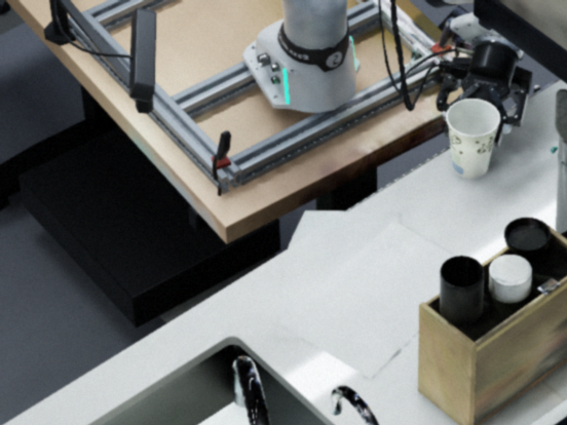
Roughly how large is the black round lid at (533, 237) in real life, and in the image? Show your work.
Actual span ≈ 6.9 cm
Endpoints: (504, 237), (550, 237)
Span in the image = 550 - 504 = 46 px
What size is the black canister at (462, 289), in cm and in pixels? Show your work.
Actual span ≈ 10.3 cm
Endpoints: (462, 255), (462, 325)
Span in the image = 325 - 255 = 70 px
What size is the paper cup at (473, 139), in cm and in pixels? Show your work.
Actual span ≈ 13.4 cm
Endpoints: (473, 98), (473, 178)
Span in the image = 178 - 98 = 80 px
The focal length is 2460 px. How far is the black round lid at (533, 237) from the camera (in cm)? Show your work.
Distance = focal length × actual span / span in the image = 2460 × 6.9 / 46 = 369.0 cm
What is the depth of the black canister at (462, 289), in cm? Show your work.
Distance = focal length × actual span / span in the image = 2460 × 10.3 / 70 = 362.0 cm
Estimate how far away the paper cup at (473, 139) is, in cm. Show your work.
Distance = focal length × actual span / span in the image = 2460 × 13.4 / 80 = 412.1 cm
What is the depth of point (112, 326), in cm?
503.7
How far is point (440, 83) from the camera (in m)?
4.47
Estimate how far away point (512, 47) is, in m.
4.11
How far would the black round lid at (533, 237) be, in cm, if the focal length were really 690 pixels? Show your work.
Distance = focal length × actual span / span in the image = 690 × 6.9 / 46 = 103.5 cm
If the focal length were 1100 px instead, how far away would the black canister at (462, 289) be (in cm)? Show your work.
Distance = focal length × actual span / span in the image = 1100 × 10.3 / 70 = 161.9 cm
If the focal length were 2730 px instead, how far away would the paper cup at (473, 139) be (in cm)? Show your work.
Distance = focal length × actual span / span in the image = 2730 × 13.4 / 80 = 457.3 cm
